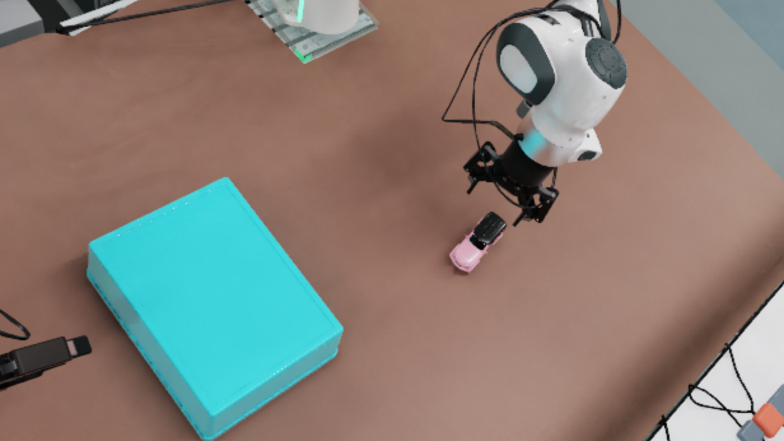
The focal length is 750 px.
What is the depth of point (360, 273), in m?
1.281
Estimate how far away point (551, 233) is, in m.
1.447
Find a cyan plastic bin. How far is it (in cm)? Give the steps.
Position in the image: (255, 334)
Edge pixels: (151, 212), (279, 394)
Size in pixels = sqrt((279 - 151)^2 + (394 - 212)^2) = 223 px
Physical size: about 32.6 cm
Depth = focal length * physical size / size in pixels = 750 * 32.6 / 223 = 109.6 cm
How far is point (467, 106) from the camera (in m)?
1.519
